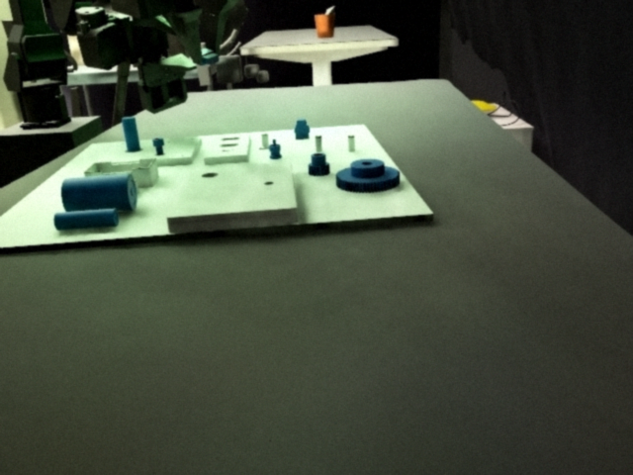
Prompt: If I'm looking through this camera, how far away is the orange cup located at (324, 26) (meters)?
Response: 2.331

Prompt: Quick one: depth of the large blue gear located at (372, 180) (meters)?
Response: 0.546

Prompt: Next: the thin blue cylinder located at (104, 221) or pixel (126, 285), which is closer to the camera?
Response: pixel (126, 285)

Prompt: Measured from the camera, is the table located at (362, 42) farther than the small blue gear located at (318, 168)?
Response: Yep

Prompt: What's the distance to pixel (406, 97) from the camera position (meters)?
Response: 1.073

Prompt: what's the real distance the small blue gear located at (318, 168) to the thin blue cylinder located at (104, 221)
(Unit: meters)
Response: 0.219

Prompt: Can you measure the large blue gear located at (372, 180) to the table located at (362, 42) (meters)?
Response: 1.698

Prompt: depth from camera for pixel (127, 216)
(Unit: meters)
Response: 0.521

